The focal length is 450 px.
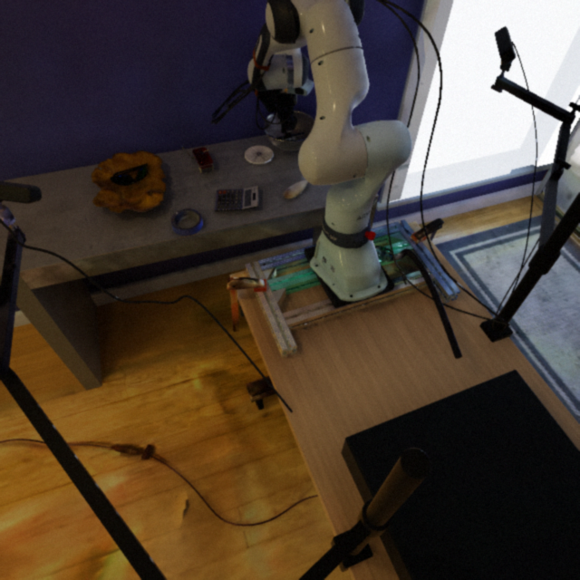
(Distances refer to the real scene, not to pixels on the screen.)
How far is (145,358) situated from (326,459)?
125.0cm

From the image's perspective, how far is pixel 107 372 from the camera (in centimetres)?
194.4

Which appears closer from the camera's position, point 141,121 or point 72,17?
point 72,17

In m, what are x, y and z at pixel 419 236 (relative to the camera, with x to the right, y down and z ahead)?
(0.369, -0.151, 1.294)

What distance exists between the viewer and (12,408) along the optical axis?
184.4cm

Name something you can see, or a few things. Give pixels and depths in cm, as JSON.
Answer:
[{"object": "grey calculator", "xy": [227, 198], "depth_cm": 147.9}, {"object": "blue tape roll", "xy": [199, 223], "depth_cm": 139.5}]

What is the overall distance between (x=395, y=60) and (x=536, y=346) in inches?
53.70

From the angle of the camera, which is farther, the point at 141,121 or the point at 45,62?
the point at 141,121

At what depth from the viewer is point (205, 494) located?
1.651 metres

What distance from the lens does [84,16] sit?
126.8 centimetres

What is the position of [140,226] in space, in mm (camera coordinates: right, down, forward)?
(-471, -200, 1421)

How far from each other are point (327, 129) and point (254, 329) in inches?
20.46

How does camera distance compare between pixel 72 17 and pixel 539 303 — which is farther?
pixel 539 303

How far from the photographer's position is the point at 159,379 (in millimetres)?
1927

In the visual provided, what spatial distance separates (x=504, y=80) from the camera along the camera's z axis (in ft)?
4.208

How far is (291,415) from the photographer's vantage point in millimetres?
1022

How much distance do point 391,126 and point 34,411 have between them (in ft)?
2.784

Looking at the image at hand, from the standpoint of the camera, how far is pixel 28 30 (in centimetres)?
124.9
